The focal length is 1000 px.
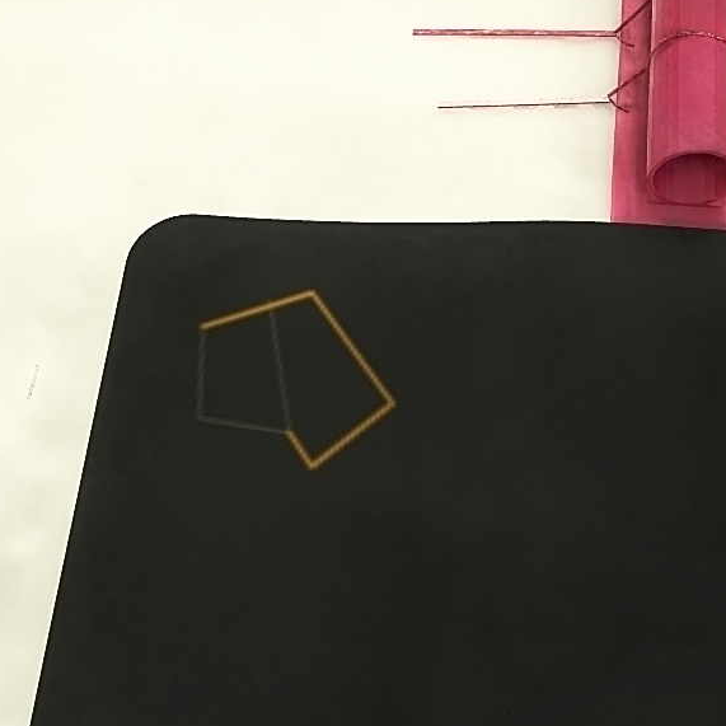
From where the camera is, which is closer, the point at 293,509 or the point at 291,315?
the point at 293,509

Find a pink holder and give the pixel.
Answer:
(697, 74)

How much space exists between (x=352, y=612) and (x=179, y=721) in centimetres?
5.1

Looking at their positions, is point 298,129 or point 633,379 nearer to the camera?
point 633,379

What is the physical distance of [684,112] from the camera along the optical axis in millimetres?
288

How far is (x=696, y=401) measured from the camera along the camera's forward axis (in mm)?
276

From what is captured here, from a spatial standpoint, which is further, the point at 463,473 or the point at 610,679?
the point at 463,473

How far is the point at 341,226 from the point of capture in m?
0.31

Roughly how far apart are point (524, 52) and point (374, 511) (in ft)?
0.55

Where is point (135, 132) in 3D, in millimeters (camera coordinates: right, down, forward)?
(-73, -73, 331)

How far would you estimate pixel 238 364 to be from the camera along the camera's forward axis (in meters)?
0.29

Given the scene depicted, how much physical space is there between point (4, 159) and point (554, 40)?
18.3 cm

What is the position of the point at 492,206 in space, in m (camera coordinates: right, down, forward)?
(0.040, -0.048, 0.311)

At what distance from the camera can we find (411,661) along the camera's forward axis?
0.25 meters

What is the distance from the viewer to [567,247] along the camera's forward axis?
0.30m

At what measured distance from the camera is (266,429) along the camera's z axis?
0.916ft

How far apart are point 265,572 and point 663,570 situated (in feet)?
0.34

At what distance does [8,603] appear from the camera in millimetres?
263
